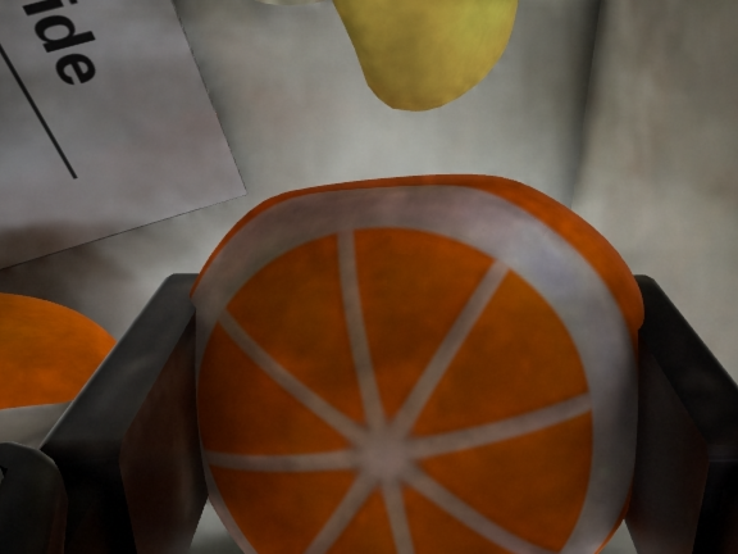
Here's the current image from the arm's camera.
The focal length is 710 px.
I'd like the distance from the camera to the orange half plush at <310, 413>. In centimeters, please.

Around 7.1 centimeters

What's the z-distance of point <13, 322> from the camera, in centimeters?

Around 13.3 centimeters

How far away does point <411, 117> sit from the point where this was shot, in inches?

Around 6.6 inches

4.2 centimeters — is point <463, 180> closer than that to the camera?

No

